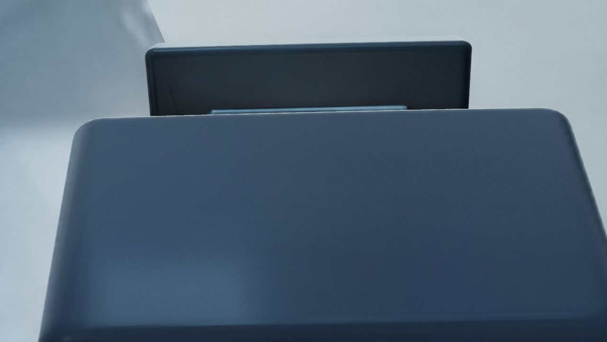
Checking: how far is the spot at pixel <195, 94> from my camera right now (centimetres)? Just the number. 8.7
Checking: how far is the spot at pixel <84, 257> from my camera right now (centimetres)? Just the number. 4.1
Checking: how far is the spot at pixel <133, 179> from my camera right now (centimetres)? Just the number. 4.6
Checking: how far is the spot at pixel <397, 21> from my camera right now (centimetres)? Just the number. 16.4
